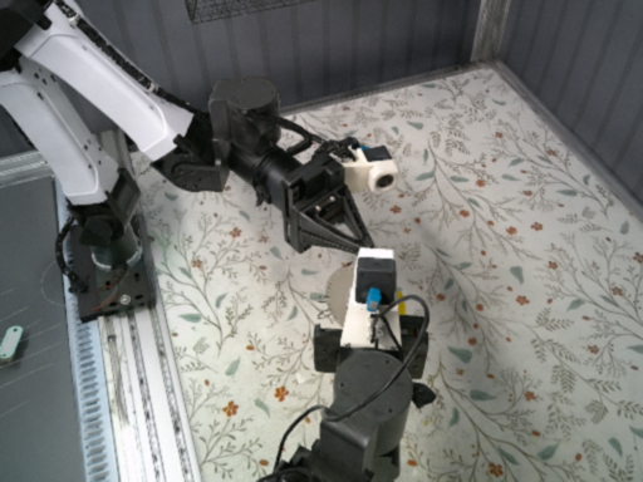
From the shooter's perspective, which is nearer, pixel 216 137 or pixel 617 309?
pixel 216 137

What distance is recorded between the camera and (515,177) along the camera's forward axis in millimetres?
1003

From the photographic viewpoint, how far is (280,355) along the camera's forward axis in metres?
0.80

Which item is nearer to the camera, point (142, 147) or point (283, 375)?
point (142, 147)

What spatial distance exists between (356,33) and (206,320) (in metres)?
0.61

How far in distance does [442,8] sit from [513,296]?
60.4 centimetres

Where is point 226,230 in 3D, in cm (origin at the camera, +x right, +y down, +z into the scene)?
(-14.6, -1.6, 94.7)

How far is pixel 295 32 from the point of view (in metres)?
1.09

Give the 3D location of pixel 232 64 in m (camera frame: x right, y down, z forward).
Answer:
(-0.158, -0.314, 1.097)

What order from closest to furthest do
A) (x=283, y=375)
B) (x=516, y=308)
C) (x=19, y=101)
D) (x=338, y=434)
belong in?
(x=338, y=434), (x=19, y=101), (x=283, y=375), (x=516, y=308)

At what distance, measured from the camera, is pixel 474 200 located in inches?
38.31

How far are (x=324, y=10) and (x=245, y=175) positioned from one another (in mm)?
509

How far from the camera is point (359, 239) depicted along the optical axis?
2.075ft

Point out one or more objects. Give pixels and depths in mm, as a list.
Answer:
- pale green key tag [14,339]: 824 mm

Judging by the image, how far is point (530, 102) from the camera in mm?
1144

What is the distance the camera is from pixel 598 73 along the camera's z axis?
1001 millimetres

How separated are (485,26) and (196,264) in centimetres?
73.3

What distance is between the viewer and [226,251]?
920 mm
